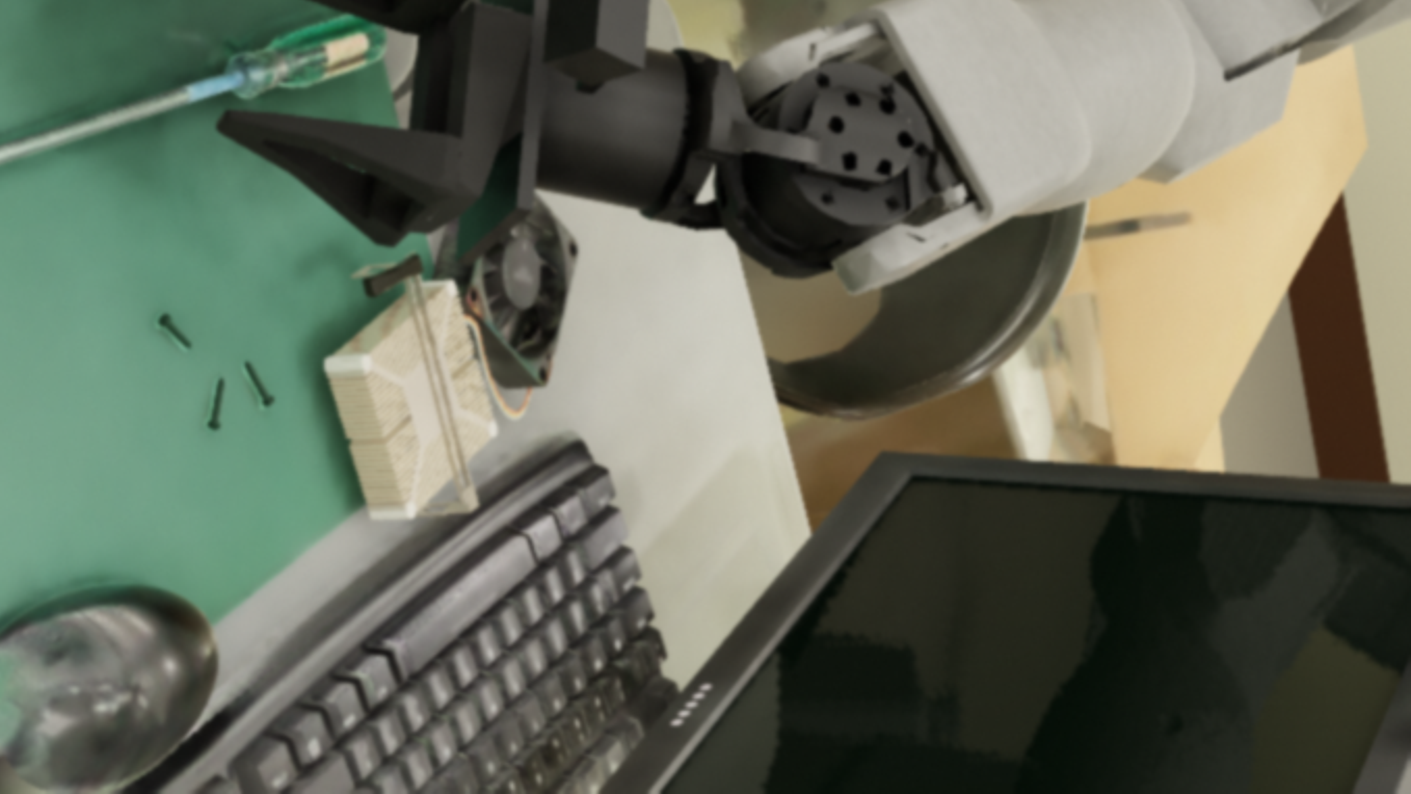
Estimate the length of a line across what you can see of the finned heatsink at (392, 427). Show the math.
Physical size ~ 7.3 cm
Edge pixels: (364, 328), (416, 511)
Size in pixels = sqrt((416 - 364)**2 + (511 - 328)**2) = 190 px
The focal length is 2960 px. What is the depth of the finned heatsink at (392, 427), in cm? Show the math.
Depth = focal length * physical size / size in pixels = 2960 * 7.3 / 190 = 113.7 cm
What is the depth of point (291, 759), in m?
1.06
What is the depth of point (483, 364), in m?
1.22
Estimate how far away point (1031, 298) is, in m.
1.73
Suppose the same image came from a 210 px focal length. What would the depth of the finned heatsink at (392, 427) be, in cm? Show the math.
Depth = focal length * physical size / size in pixels = 210 * 7.3 / 190 = 8.1 cm
